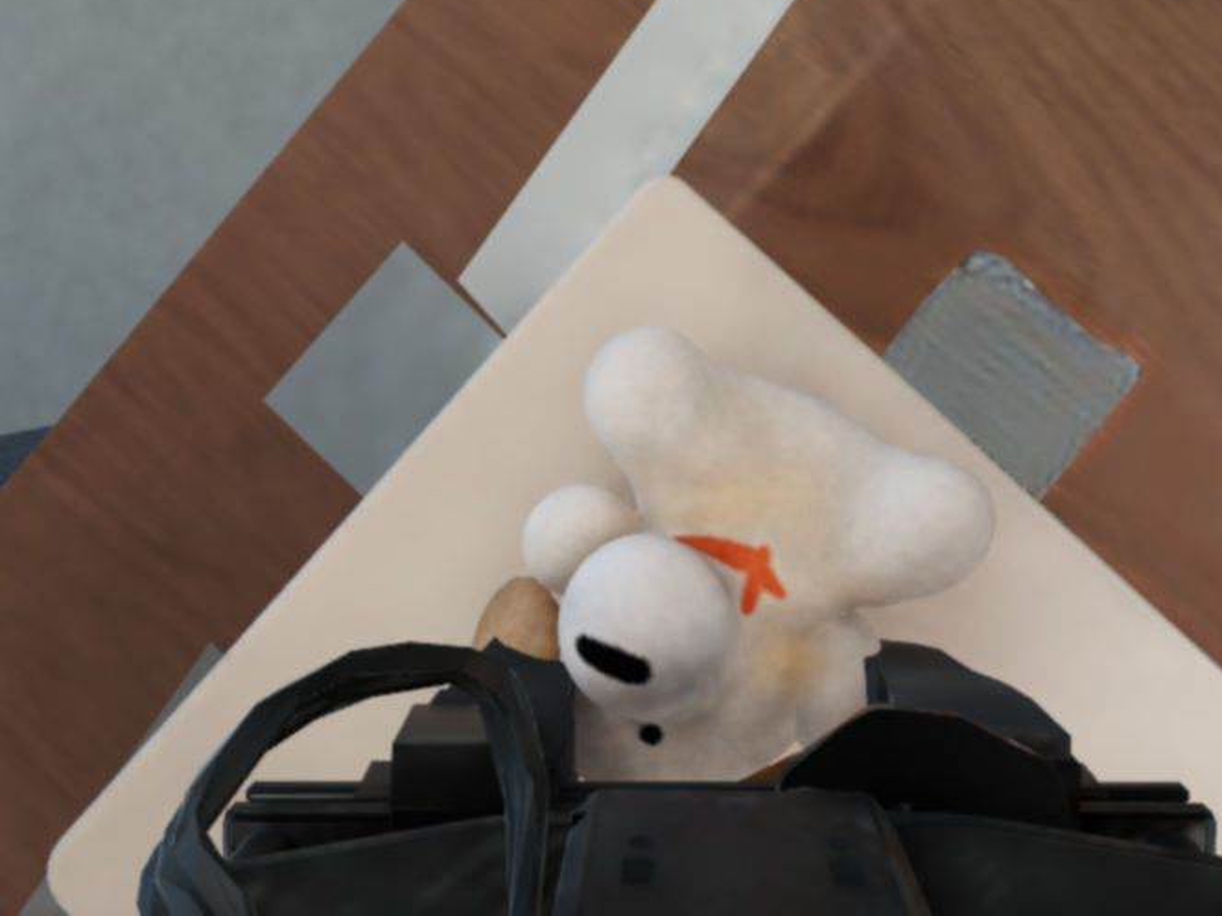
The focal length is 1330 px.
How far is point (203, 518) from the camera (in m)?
0.307
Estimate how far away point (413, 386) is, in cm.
30.3
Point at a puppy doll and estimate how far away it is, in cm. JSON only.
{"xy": [741, 515], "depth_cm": 16.1}
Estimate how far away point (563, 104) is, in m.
0.299
